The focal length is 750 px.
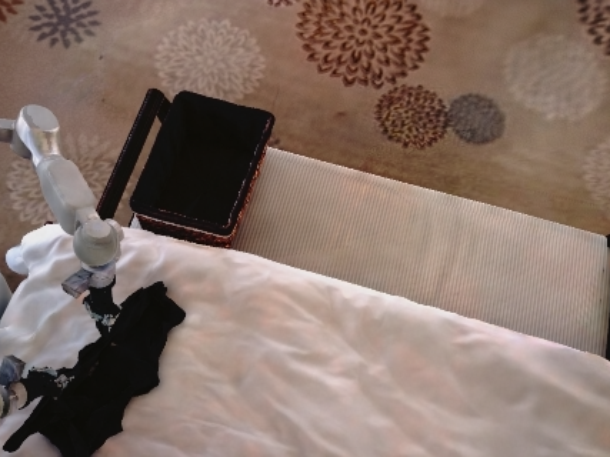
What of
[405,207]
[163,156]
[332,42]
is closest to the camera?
[163,156]

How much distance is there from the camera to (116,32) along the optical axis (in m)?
3.151

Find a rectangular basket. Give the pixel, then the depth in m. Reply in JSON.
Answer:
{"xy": [199, 150], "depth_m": 2.431}

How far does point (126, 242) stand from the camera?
6.781ft

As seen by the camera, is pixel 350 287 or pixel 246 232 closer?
pixel 350 287

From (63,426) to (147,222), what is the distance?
0.619 metres

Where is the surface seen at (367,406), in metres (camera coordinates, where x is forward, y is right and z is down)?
(1.972, 0.165, 0.466)

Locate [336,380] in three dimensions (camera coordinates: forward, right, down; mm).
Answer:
(1985, 83, 401)

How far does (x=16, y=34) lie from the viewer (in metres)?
3.098

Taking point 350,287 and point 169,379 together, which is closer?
point 169,379

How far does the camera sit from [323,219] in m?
2.383

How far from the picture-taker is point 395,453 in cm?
192.2

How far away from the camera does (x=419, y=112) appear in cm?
312.3

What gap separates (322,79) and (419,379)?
154.8cm

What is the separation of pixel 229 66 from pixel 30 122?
1513 millimetres

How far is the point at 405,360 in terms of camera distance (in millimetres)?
2026

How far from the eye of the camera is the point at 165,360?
6.459 feet

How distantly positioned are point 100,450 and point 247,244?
29.54 inches
